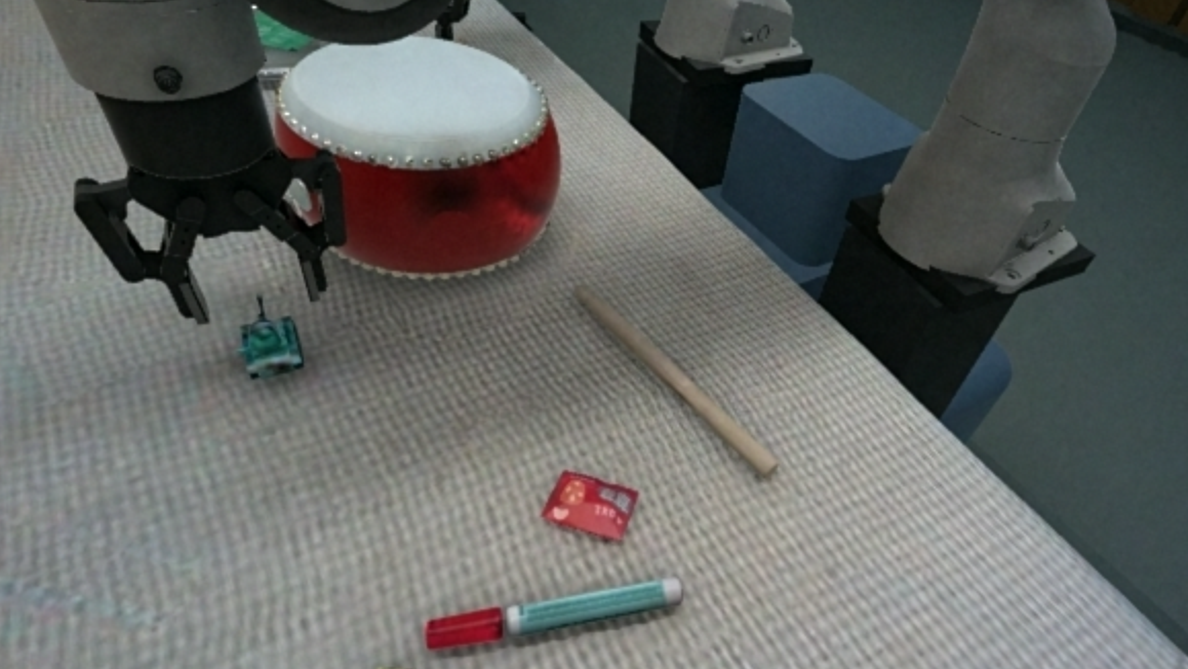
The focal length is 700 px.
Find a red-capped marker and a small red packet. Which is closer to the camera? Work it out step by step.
Red-capped marker: at (548, 612), depth ≈ 39.1 cm
Small red packet: at (596, 518), depth ≈ 44.9 cm
Depths: 39.1 < 44.9
Closer to the camera: red-capped marker
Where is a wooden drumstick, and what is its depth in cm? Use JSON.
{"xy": [612, 323], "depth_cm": 57.5}
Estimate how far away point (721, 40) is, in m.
0.951
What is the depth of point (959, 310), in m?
0.671
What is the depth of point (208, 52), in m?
0.337
